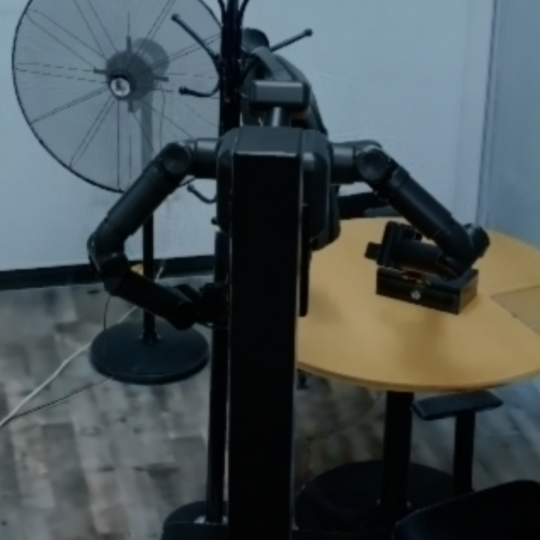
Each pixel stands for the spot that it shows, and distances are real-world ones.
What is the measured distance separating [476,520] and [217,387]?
884 millimetres

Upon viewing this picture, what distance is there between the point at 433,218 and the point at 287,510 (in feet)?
2.522

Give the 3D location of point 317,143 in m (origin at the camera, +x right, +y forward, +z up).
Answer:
(0.111, 3.859, 0.292)

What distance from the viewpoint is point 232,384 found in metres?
3.832

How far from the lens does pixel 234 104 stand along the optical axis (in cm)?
425.7

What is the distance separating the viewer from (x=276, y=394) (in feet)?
12.577

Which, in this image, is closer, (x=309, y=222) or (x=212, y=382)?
(x=309, y=222)

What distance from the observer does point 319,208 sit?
12.569 ft

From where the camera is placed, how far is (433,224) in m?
3.895

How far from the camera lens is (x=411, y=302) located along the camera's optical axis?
4557 millimetres

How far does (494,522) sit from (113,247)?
44.27 inches

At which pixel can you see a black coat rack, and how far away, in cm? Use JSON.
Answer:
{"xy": [235, 17], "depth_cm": 415.1}

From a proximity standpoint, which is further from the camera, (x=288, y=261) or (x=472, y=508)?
(x=472, y=508)

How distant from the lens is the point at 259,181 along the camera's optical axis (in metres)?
3.607

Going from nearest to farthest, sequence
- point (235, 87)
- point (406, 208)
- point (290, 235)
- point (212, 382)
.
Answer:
point (290, 235)
point (406, 208)
point (235, 87)
point (212, 382)

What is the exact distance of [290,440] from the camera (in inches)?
153.15

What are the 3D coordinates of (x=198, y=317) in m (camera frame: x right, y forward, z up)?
(-0.180, 4.195, -0.120)

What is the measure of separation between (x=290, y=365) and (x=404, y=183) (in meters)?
0.505
